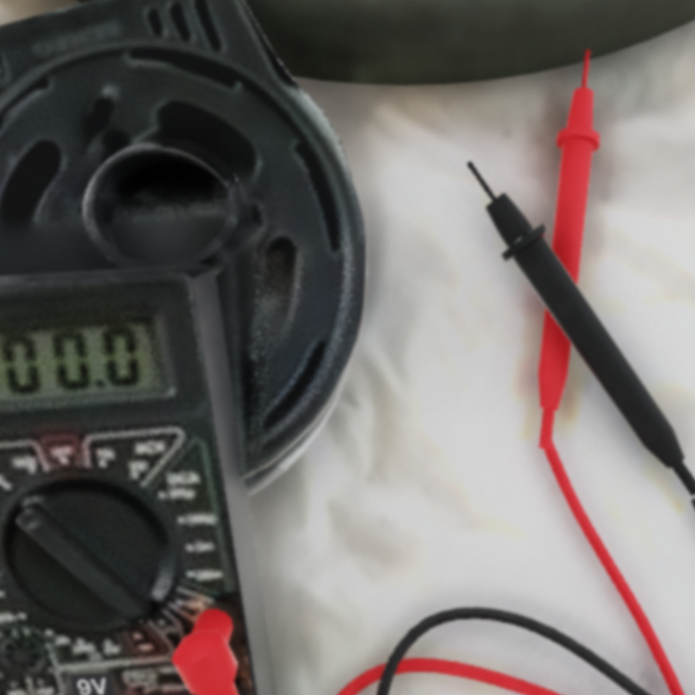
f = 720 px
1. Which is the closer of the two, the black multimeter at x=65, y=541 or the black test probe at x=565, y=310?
The black multimeter
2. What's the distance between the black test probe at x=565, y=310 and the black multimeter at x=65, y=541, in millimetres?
Around 140 mm
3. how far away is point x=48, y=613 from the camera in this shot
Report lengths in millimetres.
Around 172 mm
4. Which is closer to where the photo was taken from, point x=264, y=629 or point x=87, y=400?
Point x=87, y=400
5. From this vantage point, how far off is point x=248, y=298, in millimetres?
Around 189 mm
